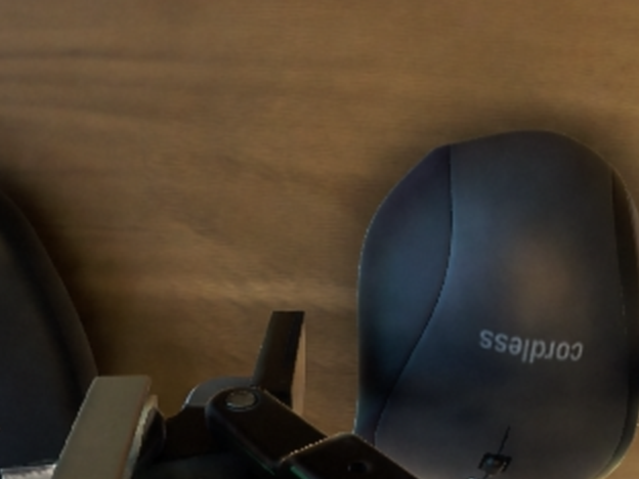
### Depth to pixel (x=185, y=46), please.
Estimated at 14.4cm.

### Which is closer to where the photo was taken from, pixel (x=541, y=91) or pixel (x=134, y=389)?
Pixel (x=134, y=389), I think.

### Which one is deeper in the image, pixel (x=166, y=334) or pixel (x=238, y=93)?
Pixel (x=166, y=334), I'd say.

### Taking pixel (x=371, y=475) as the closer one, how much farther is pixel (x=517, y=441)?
5.3cm behind.

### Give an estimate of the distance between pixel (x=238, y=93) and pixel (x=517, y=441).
I'd say 9.3cm.

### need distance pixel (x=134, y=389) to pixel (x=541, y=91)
Looks like 9.9cm.

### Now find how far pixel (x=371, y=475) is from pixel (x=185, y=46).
Approximately 9.6cm.

